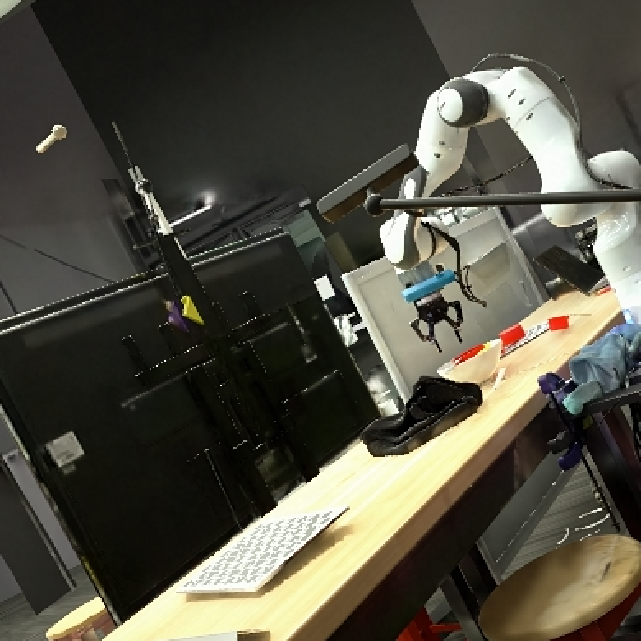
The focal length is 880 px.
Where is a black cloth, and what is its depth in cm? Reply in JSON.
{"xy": [451, 406], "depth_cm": 179.4}
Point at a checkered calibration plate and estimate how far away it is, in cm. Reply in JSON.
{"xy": [229, 572], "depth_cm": 139.4}
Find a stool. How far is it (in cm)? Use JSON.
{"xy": [566, 587], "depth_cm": 154.9}
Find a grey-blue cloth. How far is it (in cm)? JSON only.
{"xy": [600, 375], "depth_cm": 161.0}
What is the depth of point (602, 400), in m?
1.603
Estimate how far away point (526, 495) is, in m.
3.009
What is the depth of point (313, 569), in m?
1.246
